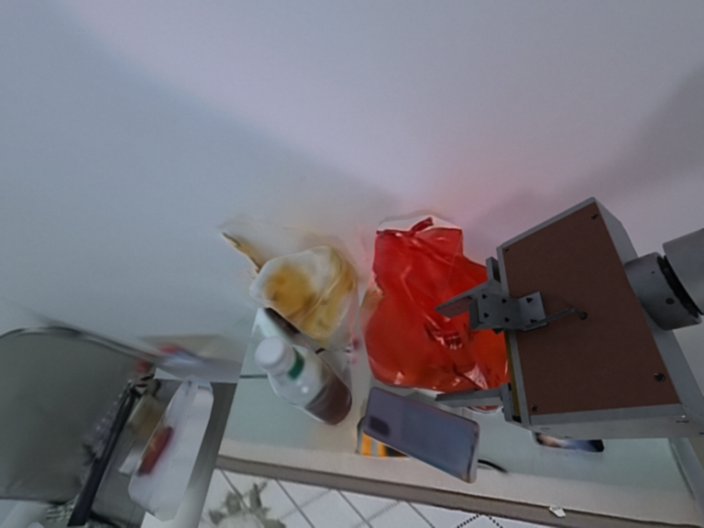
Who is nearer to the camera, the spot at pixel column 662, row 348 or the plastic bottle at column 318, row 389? the spot at pixel column 662, row 348
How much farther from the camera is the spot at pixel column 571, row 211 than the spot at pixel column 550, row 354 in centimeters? approx. 3.3 cm
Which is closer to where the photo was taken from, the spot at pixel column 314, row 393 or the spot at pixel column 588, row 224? the spot at pixel column 588, row 224
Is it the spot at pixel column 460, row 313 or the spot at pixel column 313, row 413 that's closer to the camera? the spot at pixel column 460, row 313
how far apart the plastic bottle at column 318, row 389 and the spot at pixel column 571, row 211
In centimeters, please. approx. 35.3 cm
